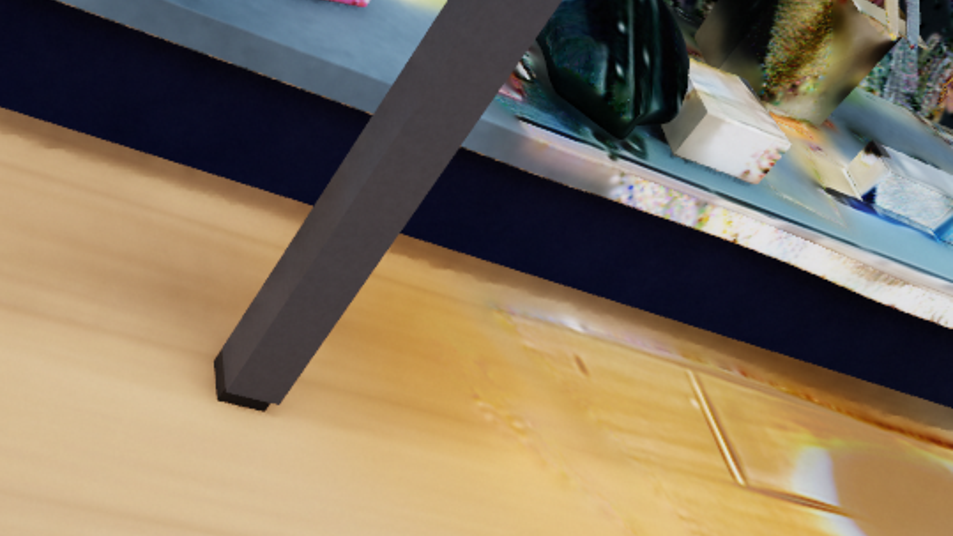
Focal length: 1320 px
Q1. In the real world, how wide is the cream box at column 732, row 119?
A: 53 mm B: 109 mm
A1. B: 109 mm

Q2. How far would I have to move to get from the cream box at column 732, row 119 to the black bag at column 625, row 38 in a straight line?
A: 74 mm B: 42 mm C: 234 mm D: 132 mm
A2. D: 132 mm

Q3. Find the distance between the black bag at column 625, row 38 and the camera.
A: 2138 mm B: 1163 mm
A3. B: 1163 mm

